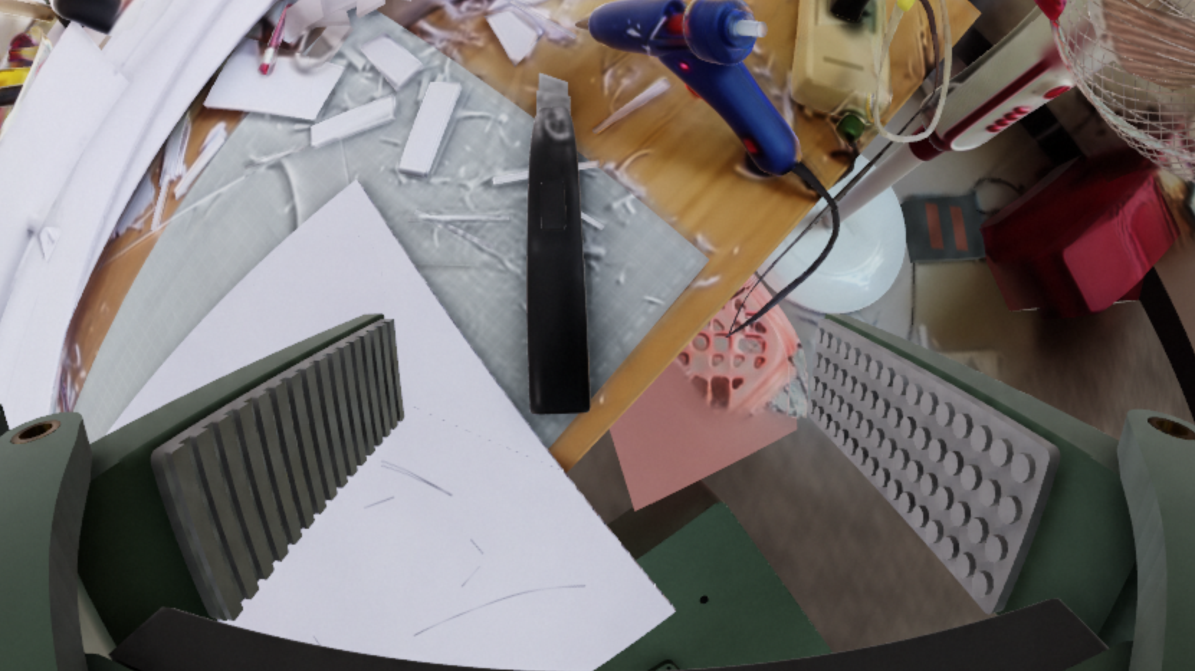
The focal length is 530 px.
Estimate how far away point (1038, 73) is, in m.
0.326
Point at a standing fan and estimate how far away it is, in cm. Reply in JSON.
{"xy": [1014, 78], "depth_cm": 35.7}
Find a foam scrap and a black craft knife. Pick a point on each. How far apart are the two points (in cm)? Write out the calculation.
Foam scrap: at (422, 140), depth ≈ 26.2 cm
Black craft knife: at (547, 207), depth ≈ 24.6 cm
Gap in the image plane ≈ 8.8 cm
Depth gap = 26.2 - 24.6 = 1.6 cm
Straight-line distance = √(gap in the image plane² + depth gap²) = √(8.8² + 1.6²) = 8.9 cm
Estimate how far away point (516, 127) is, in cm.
26.9
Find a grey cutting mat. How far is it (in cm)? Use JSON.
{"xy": [479, 285], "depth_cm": 26.6}
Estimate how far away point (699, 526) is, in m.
0.636
